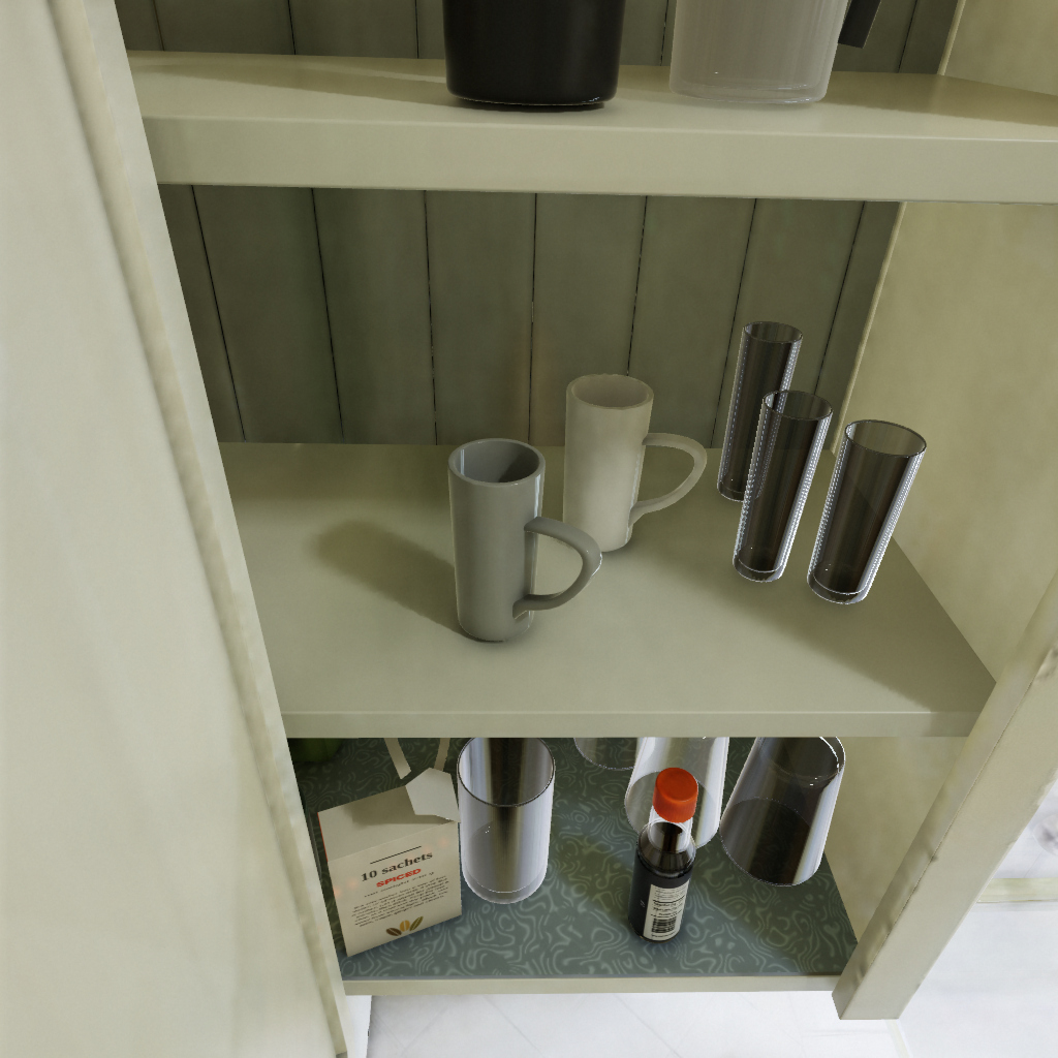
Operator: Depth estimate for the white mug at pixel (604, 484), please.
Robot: approx. 19.8 inches
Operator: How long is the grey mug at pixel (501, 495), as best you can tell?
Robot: approx. 4.3 inches
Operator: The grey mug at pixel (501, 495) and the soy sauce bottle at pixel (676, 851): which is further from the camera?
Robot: the soy sauce bottle
